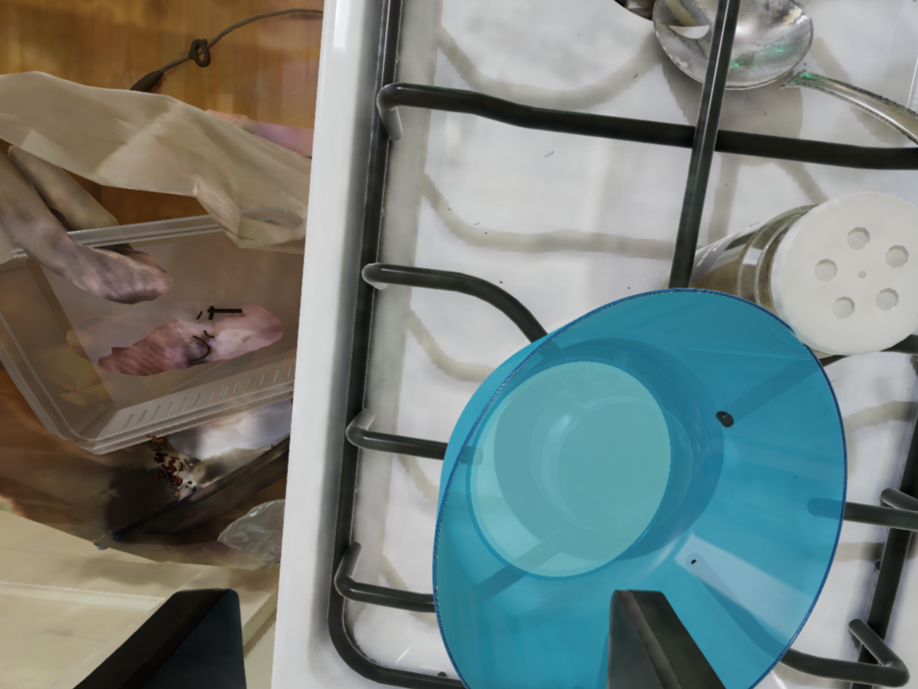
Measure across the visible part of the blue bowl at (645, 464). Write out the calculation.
True size ≈ 12.2 cm
Opposite edges: (433, 600), (844, 432)
Apparent size = √((844 − 433)² + (600 − 432)²) = 444 px
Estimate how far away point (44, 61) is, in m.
1.093
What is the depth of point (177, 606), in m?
0.061
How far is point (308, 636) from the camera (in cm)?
20.3
